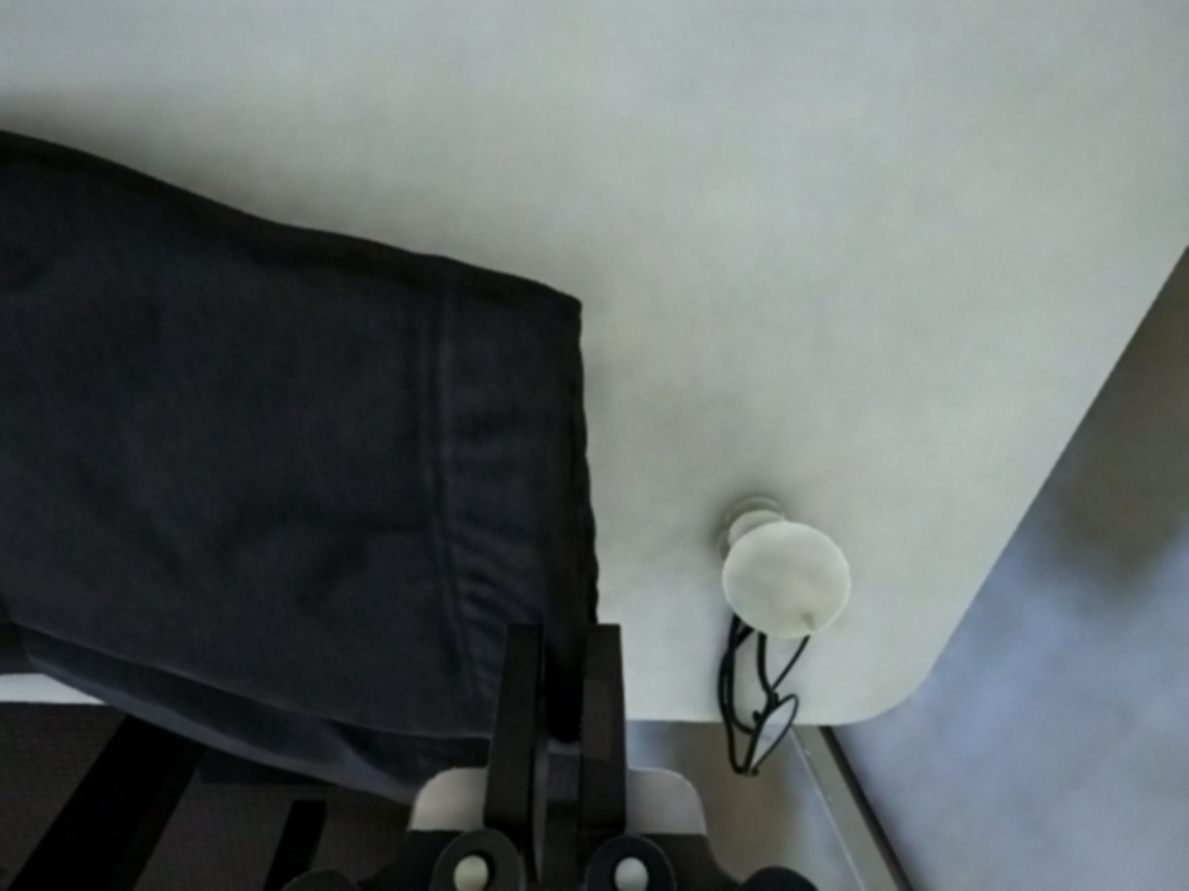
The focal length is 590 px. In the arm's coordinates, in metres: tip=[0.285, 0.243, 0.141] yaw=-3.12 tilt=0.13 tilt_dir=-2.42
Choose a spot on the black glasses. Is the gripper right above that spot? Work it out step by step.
Black glasses: at (770, 721)
Where the gripper would land: (546, 406)
Error right in the picture ≈ 0.112 m
Error up in the picture ≈ -0.182 m
Picture right, in the arm's axes = (cos(yaw), sin(yaw)) = (cos(-3.12), sin(-3.12)) = (-1.000, -0.022)
Picture up, in the arm's axes = (-sin(yaw), cos(yaw)) = (0.022, -1.000)
Move = error right * picture right + error up * picture up = 0.112 * (-1.000, -0.022) + (-0.182) * (0.022, -1.000) = (-0.116, 0.180) m
New position = tip + move = (0.285, 0.243) + (-0.116, 0.180) = (0.169, 0.423) m
Distance to move = sqrt((-0.116)^2 + 0.180^2) = 0.214 m
Lined up (within 0.02 m)? 0.214 >= 0.02, so no
